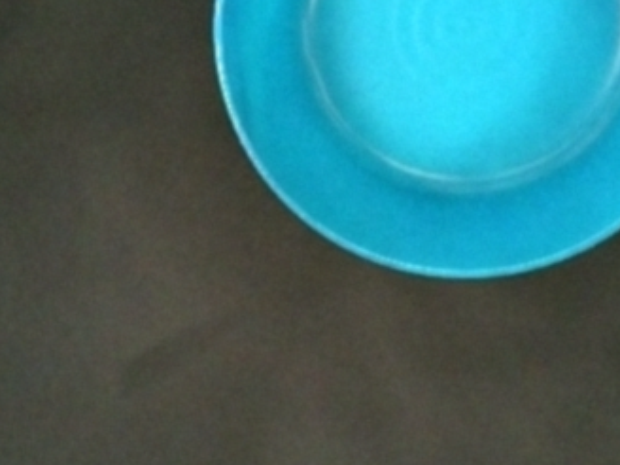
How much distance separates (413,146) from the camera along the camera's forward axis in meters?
0.314

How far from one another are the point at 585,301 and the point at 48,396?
0.537 ft

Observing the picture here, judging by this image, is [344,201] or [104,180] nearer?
[344,201]

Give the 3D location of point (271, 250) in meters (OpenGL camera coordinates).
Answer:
(-0.011, -0.005, -0.330)

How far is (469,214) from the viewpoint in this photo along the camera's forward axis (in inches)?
11.76

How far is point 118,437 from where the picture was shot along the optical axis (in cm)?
35.0

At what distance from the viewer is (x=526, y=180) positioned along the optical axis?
0.307 m

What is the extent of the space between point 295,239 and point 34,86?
8.9cm

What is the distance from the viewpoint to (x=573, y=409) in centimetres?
32.5

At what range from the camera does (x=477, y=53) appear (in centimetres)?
30.6

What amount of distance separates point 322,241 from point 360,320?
0.084ft

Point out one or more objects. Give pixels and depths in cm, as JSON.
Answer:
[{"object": "blue bowl", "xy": [454, 91], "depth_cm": 30.9}]

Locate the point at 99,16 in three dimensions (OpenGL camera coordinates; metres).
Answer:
(-0.060, 0.062, -0.324)

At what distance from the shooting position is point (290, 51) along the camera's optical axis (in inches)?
12.04

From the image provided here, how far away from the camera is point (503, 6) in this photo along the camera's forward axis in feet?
0.991

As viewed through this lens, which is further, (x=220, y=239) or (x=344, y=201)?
(x=220, y=239)

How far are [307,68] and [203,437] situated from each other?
0.117 metres
